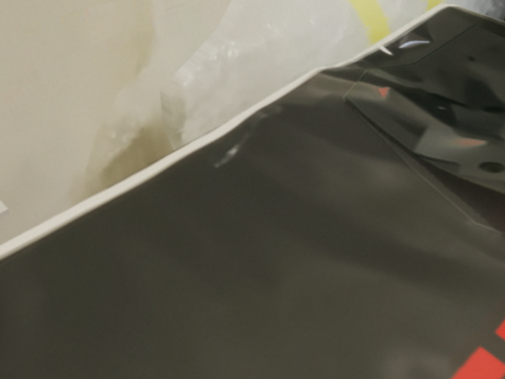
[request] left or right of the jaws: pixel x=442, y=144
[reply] Right
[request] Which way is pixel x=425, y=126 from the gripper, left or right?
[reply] Right
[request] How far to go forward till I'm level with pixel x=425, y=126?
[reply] 17.5 cm
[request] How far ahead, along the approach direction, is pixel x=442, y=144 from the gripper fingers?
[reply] 16.2 cm
